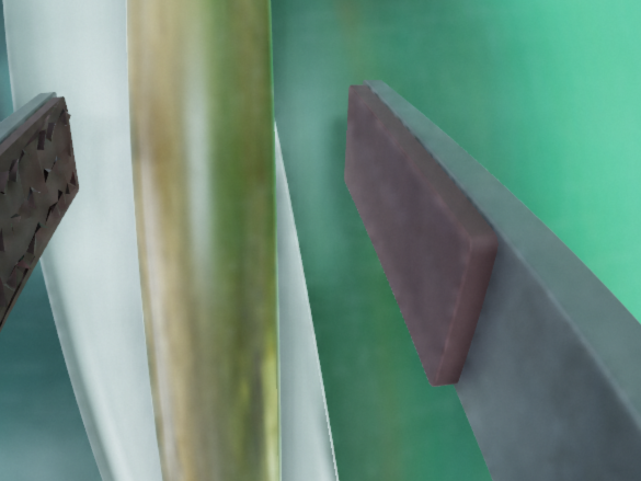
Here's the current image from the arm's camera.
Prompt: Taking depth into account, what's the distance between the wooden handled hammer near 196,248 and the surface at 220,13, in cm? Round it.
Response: 4cm

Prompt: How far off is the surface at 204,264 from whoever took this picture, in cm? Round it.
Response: 9cm

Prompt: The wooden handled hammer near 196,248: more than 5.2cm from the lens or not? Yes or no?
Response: yes

